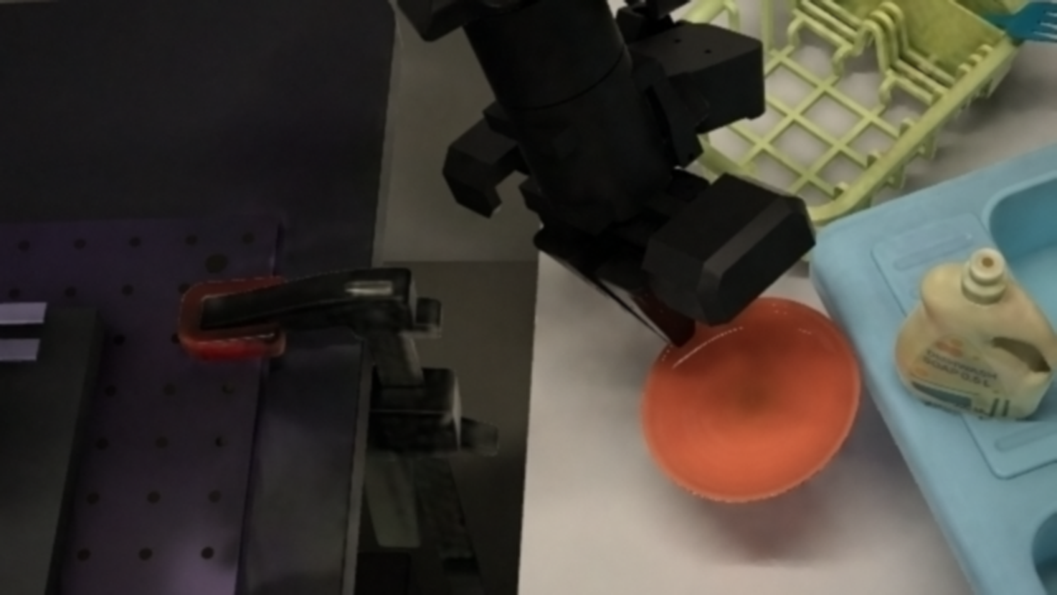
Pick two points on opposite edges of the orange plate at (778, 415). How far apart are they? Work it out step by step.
Physical span ≈ 9.9 cm
Edges: (646, 442), (856, 362)
Apparent span = √((856 - 646)² + (442 - 362)²) = 225 px
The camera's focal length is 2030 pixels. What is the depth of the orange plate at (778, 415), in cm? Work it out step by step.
Distance from the camera = focal length × physical span / apparent span = 2030 × 9.9 / 225 = 89.3 cm
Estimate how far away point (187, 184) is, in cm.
93.1
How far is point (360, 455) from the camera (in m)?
0.861
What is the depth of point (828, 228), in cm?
90.3
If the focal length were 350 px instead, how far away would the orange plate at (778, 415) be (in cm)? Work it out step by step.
Distance from the camera = focal length × physical span / apparent span = 350 × 9.9 / 225 = 15.4 cm
